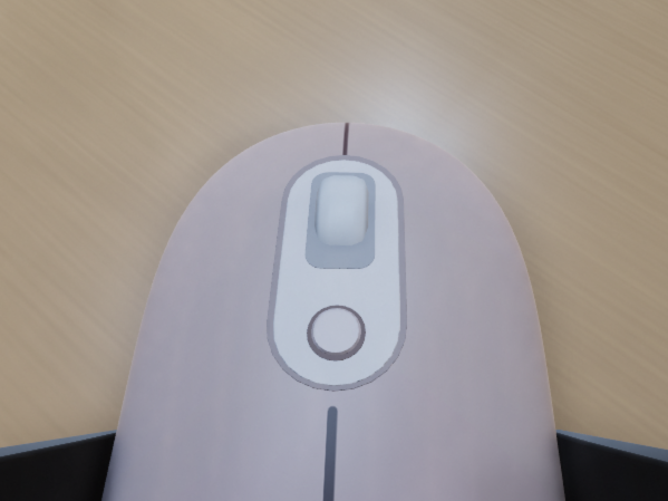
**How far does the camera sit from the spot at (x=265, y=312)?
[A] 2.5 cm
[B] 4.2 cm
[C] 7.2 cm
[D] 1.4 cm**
C

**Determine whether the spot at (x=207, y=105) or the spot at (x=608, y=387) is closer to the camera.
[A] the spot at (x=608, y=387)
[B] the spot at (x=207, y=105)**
A

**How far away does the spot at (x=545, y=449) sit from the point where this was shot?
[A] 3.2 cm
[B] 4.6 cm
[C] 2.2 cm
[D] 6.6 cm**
D

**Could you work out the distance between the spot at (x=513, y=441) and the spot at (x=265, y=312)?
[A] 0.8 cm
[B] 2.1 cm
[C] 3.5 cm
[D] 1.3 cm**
C

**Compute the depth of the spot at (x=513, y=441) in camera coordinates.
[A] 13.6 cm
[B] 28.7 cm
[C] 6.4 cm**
C

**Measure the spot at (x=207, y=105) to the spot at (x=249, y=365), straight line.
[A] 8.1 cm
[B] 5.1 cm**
A

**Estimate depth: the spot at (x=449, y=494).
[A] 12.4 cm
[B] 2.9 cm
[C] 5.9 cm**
C

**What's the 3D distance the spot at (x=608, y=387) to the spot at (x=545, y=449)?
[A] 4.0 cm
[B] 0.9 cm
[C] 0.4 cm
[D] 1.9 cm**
A

